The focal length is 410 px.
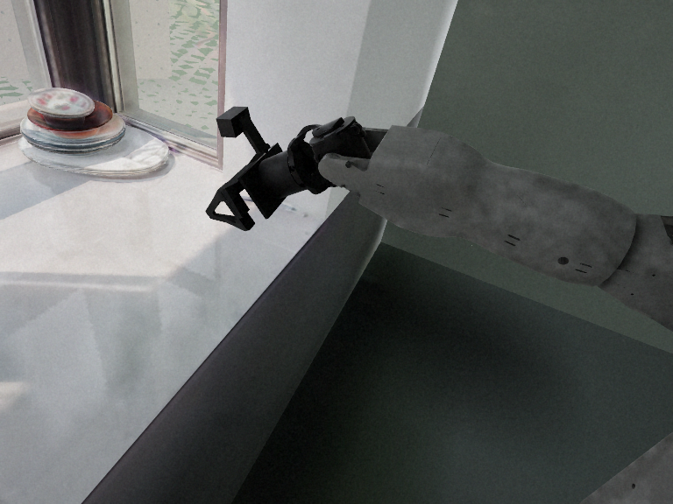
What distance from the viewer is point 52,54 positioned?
921 millimetres

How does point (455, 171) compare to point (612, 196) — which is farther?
point (612, 196)

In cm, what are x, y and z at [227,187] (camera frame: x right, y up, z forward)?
(-13.8, 8.2, 51.7)

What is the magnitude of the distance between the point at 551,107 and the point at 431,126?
0.47 m

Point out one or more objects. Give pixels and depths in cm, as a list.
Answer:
- small patterned dish (61, 102): 88.0 cm
- plate (97, 116): 93.2 cm

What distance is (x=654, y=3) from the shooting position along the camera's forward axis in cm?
133.9

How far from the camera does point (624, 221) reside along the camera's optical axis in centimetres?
40.8

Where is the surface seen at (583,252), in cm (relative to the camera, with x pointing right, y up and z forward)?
(24.9, 0.0, 41.0)

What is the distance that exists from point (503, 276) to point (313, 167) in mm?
1752

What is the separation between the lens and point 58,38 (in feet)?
3.00

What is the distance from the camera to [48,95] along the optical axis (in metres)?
0.88

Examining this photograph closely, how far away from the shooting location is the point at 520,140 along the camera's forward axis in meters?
1.70

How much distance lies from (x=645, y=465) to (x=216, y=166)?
92.4 centimetres

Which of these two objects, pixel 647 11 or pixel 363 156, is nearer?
pixel 363 156

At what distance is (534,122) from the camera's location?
1642 millimetres

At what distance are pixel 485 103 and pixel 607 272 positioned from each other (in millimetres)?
1445

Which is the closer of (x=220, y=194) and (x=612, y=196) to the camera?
(x=220, y=194)

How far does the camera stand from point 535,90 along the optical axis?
158.5 cm
